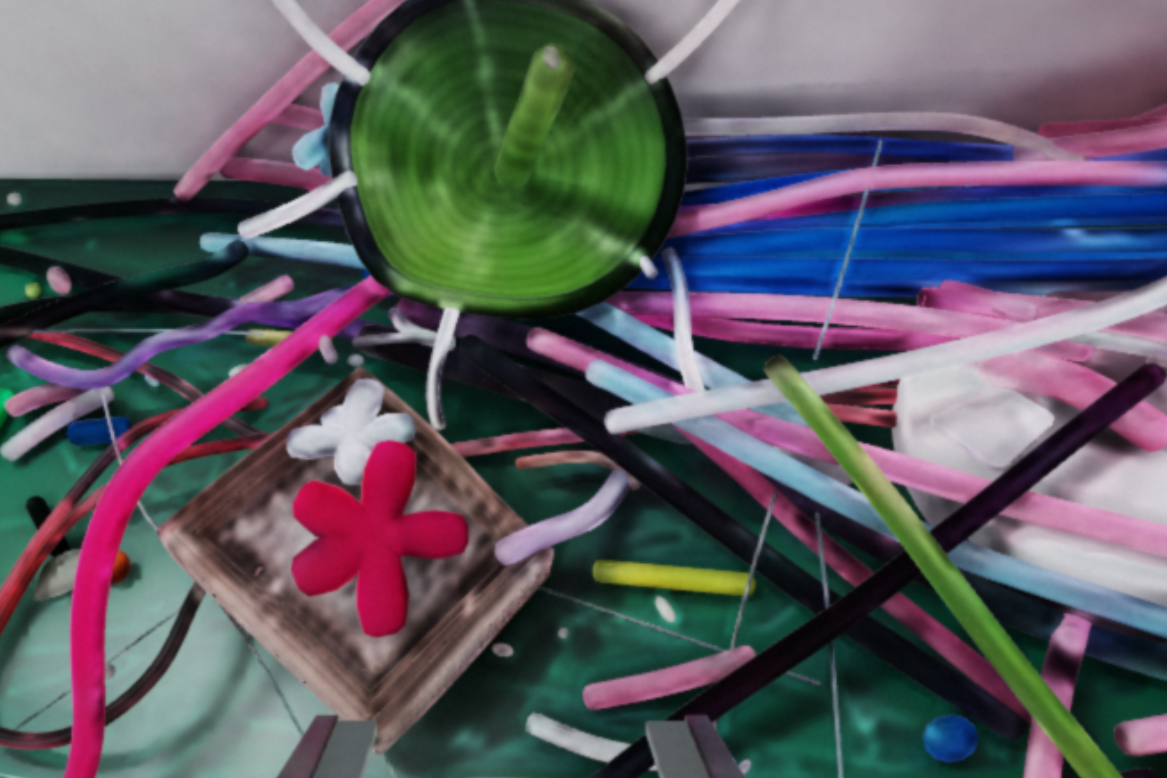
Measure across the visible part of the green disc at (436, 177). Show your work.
Physical span ≈ 12.6 cm
Edge pixels: (293, 158), (678, 211)
Apparent span = √((678 - 293)² + (211 - 158)²) = 389 px
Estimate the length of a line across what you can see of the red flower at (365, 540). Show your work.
Physical span ≈ 4.0 cm
Edge pixels: (325, 593), (416, 477)
Apparent span = √((416 - 325)² + (593 - 477)²) = 147 px
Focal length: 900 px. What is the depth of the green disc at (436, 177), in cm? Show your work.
Distance = focal length · physical span / apparent span = 900 · 12.6 / 389 = 29.2 cm
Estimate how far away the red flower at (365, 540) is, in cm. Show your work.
Distance = focal length · physical span / apparent span = 900 · 4.0 / 147 = 24.5 cm
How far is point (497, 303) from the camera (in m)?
0.284
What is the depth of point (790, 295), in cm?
28.5
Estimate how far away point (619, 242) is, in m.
0.301
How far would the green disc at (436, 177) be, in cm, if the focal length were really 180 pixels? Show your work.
Distance = focal length · physical span / apparent span = 180 · 12.6 / 389 = 5.8 cm
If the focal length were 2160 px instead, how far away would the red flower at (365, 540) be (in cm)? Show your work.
Distance = focal length · physical span / apparent span = 2160 · 4.0 / 147 = 58.8 cm
